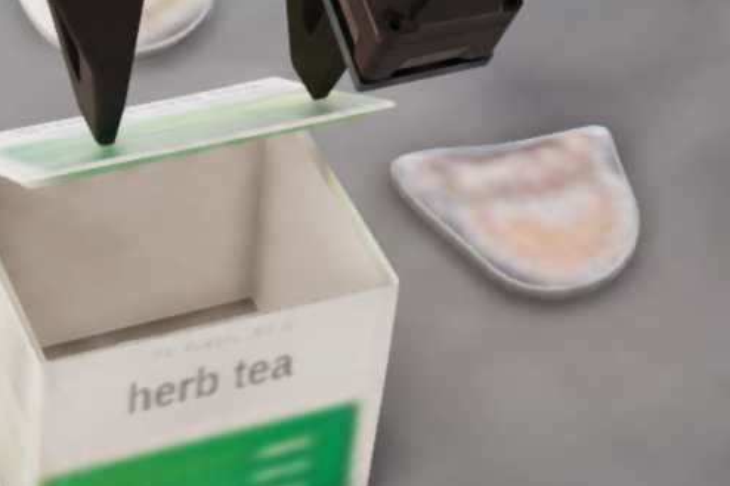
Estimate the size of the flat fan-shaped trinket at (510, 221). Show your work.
Real span ≈ 5.6 cm
Edges: (437, 232), (636, 203)
Span in the image = √((636 - 437)² + (232 - 203)²) = 201 px
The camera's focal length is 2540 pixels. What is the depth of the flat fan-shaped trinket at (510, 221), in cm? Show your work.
Depth = focal length · real span / span in the image = 2540 · 5.6 / 201 = 70.8 cm
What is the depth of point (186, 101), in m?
0.59
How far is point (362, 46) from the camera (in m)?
0.42
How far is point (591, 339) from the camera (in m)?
0.66
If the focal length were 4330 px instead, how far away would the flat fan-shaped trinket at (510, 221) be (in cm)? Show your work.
Depth = focal length · real span / span in the image = 4330 · 5.6 / 201 = 120.6 cm
